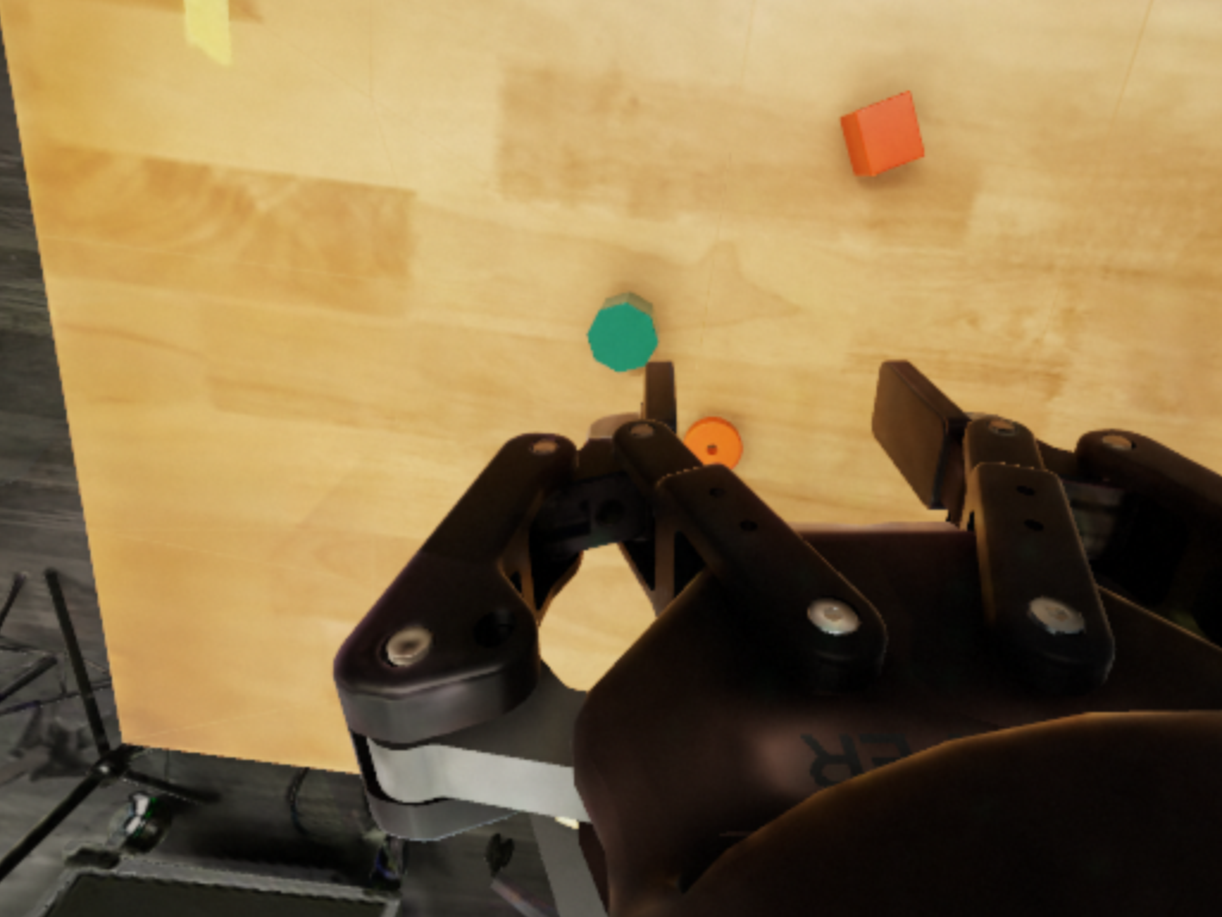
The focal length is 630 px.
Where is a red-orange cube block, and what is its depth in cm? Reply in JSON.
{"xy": [892, 141], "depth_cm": 31.4}
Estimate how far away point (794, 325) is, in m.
0.377
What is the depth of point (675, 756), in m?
0.062
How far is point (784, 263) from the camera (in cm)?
36.7
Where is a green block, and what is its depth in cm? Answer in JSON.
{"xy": [632, 339], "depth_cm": 34.4}
